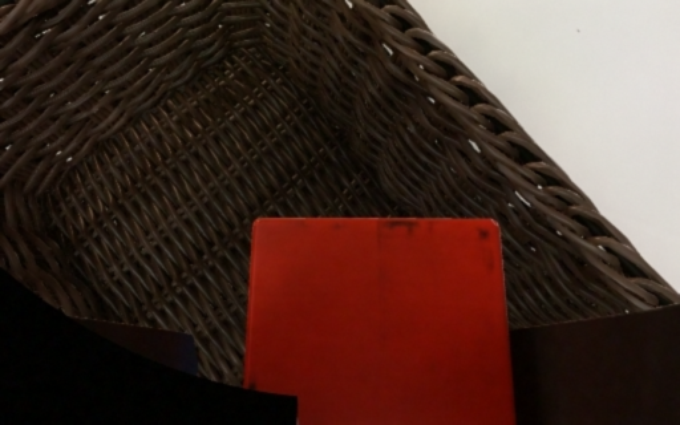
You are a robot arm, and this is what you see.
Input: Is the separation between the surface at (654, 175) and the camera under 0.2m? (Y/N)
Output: N
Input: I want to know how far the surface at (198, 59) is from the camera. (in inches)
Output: 8.4in
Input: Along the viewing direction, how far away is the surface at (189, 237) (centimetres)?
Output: 19.4cm
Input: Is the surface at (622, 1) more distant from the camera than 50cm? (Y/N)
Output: N
